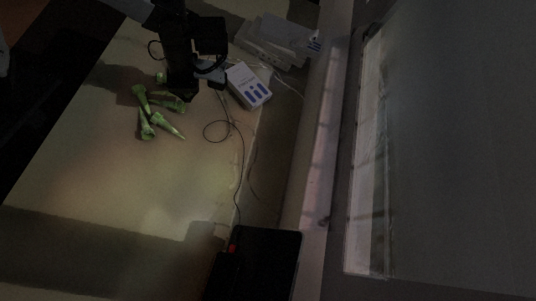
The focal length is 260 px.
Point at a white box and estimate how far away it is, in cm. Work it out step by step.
Pixel: (239, 86)
Endpoints: (230, 67), (262, 103)
Size in pixels = sqrt((262 - 230)**2 + (103 - 67)**2) = 48 px
Real size ~ 14.4 cm
Distance from the camera = focal length * real size / size in pixels = 260 * 14.4 / 48 = 78.0 cm
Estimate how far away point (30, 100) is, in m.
0.602
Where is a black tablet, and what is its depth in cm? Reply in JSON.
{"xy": [266, 258], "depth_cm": 49.8}
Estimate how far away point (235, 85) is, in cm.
76.8
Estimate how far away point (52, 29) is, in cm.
146.1
